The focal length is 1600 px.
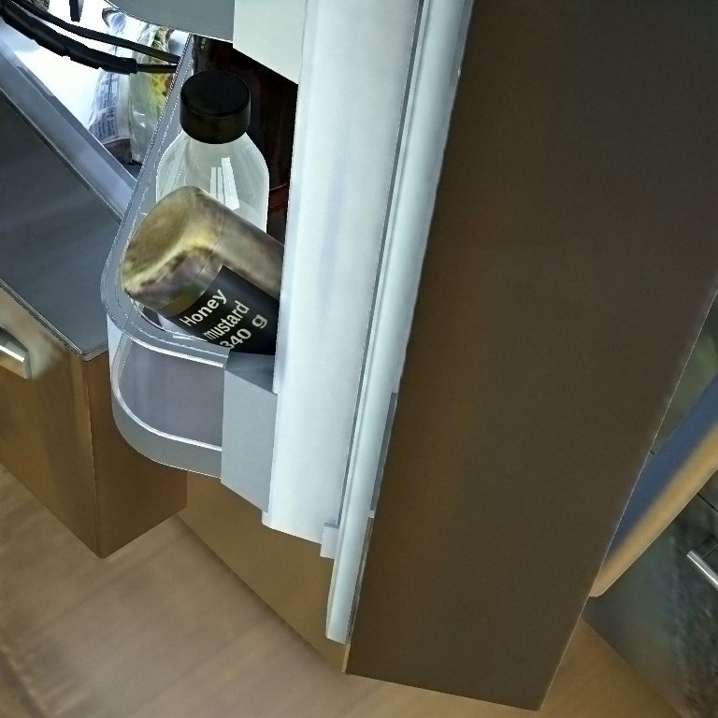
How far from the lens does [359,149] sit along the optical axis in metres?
0.562

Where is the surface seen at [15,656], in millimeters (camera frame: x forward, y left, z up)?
(1696, 365, -316)

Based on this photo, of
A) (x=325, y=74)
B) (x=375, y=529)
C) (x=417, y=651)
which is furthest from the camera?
(x=417, y=651)

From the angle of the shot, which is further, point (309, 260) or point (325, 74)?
point (309, 260)

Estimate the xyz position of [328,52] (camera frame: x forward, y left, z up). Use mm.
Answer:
(532, 10, 102)

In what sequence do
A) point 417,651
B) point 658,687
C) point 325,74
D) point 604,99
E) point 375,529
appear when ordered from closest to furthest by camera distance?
point 604,99, point 325,74, point 375,529, point 417,651, point 658,687

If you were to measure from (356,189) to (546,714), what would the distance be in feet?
4.046

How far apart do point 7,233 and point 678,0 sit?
0.603 metres

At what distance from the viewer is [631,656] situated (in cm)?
166.7

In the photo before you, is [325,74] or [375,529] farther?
[375,529]

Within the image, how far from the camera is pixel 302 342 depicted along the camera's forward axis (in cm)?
65.6

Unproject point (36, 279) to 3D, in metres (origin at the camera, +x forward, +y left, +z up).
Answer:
(0.943, 0.190, 0.047)

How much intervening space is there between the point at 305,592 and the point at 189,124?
1.002 meters

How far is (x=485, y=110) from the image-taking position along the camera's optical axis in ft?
1.581

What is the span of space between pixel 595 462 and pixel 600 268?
0.358 ft

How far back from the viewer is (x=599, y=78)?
46.5cm

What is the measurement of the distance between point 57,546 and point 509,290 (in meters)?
1.319

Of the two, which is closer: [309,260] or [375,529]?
[309,260]

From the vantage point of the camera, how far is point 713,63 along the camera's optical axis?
17.85 inches

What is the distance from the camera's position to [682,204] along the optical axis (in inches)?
19.61

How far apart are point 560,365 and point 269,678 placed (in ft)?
3.937

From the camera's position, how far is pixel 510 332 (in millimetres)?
560

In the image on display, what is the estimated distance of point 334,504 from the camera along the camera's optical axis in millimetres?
743
